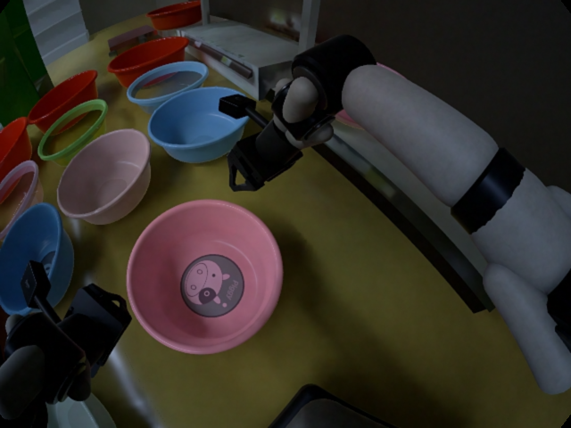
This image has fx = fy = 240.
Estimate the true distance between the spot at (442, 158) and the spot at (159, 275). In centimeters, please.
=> 58
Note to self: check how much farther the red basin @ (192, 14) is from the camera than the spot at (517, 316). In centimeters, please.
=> 112
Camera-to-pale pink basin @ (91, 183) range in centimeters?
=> 65
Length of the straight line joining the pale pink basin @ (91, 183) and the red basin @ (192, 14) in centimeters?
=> 143
